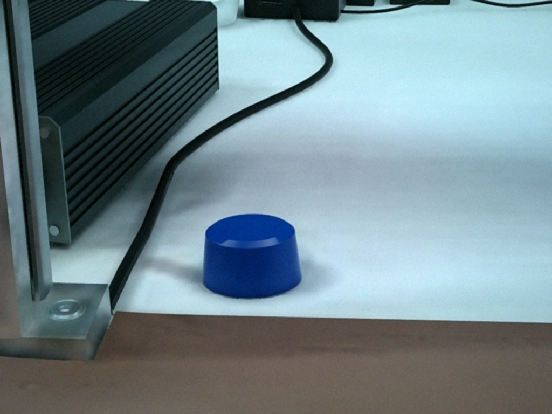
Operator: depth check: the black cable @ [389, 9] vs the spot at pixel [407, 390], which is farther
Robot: Between the black cable @ [389, 9] and the spot at pixel [407, 390], the object deeper in the scene is the black cable @ [389, 9].
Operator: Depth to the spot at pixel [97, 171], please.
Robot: In camera coordinates, the spot at pixel [97, 171] has a depth of 46.5 centimeters.
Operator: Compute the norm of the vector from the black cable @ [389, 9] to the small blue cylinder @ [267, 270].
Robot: The distance from the black cable @ [389, 9] to the small blue cylinder @ [267, 270] is 51.6 centimeters.
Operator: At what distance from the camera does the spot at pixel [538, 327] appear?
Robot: The depth of the spot at pixel [538, 327] is 35.4 centimeters.
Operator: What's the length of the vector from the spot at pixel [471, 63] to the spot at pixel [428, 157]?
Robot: The spot at pixel [471, 63] and the spot at pixel [428, 157] sit about 20.2 centimeters from each other.
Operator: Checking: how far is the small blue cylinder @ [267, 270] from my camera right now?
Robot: The small blue cylinder @ [267, 270] lies at roughly 39.7 centimeters from the camera.
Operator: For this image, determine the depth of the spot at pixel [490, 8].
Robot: Relative to the camera, the spot at pixel [490, 8] sits at a depth of 89.5 centimeters.
